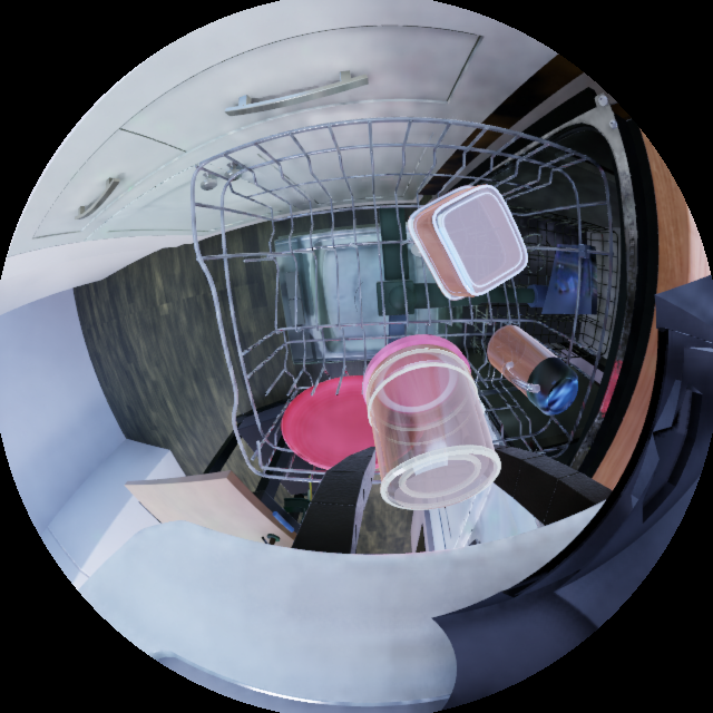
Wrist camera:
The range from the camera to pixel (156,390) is 49.1 inches.
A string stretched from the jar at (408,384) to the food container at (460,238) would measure 6.9 inches.
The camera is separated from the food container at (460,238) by 8.6 inches.
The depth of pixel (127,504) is 36.2 inches.
